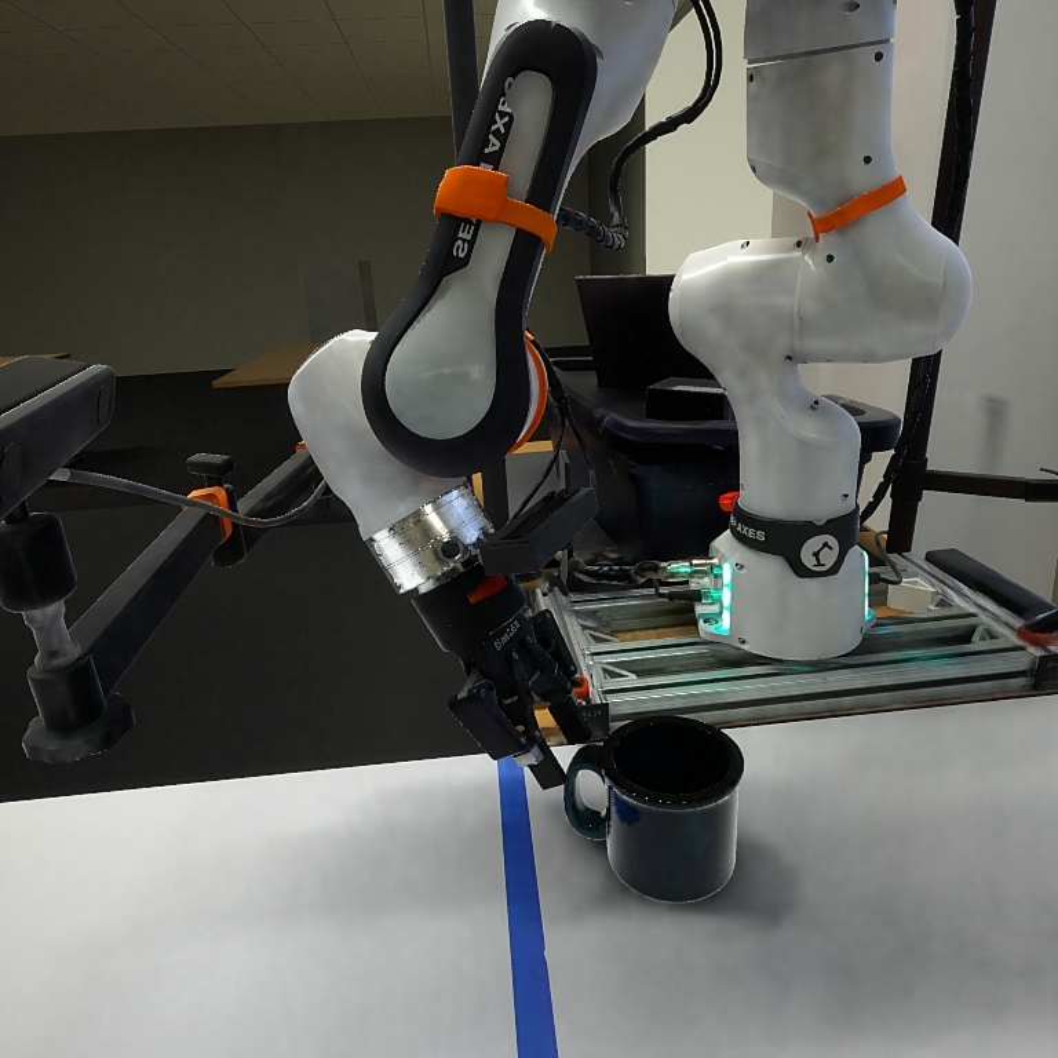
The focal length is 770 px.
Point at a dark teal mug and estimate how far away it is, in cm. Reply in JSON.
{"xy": [645, 780], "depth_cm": 61.3}
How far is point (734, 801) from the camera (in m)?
0.54
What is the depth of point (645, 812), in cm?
52.4
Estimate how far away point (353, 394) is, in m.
0.52
